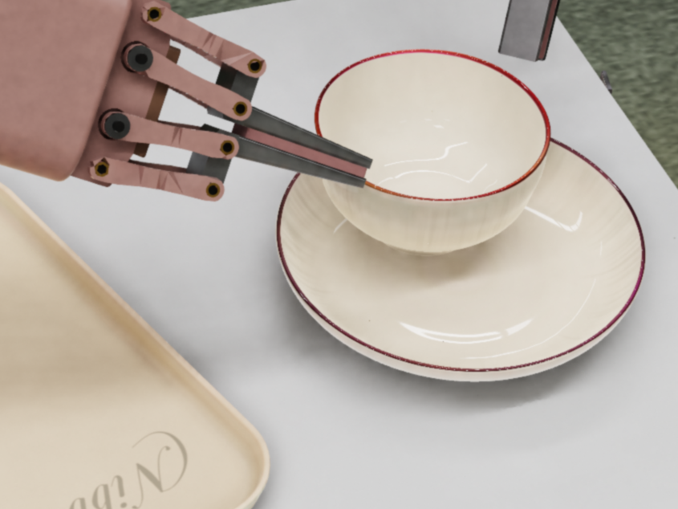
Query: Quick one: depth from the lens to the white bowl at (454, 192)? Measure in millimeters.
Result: 991 mm.
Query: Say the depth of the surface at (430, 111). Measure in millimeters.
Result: 1005 mm.
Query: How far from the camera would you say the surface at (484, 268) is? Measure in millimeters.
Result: 968 mm.
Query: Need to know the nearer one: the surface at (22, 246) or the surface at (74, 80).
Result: The surface at (74, 80).
